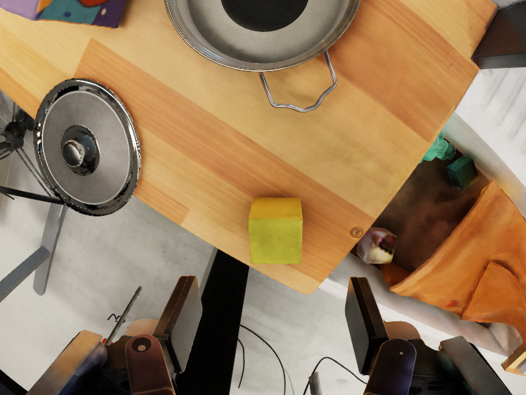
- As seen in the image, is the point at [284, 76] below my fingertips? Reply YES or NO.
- NO.
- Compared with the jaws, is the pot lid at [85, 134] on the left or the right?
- The pot lid at [85, 134]? left.
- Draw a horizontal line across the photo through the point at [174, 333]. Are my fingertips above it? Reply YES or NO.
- YES.
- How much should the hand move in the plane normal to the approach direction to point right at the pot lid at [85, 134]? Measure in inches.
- It's 5.0 in left and 2.4 in up.
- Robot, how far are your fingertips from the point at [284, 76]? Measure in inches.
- My estimate: 4.4 in.
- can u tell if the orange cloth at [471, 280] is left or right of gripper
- Right for the orange cloth at [471, 280].
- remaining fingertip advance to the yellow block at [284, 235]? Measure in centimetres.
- The yellow block at [284, 235] is 3.7 cm ahead.
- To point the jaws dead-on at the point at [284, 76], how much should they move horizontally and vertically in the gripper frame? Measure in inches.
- Aligning the claw with the point at [284, 76] in the end effector's frame takes 0.2 in right and 3.6 in up.
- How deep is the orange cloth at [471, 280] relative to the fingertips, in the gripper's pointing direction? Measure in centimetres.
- It's 9.3 cm.
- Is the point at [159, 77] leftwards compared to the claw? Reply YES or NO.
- YES.
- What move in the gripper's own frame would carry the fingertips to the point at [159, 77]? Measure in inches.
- You'd move 2.7 in left, 3.7 in up and 2.6 in forward.
